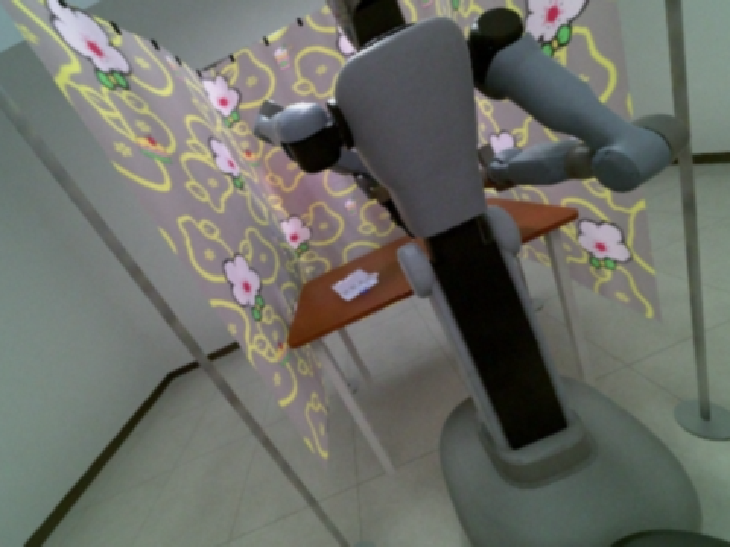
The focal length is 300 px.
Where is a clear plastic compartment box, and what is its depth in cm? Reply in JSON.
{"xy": [358, 283], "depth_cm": 110.5}
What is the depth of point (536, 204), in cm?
112.2
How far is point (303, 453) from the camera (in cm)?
153.5
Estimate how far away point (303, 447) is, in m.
1.571
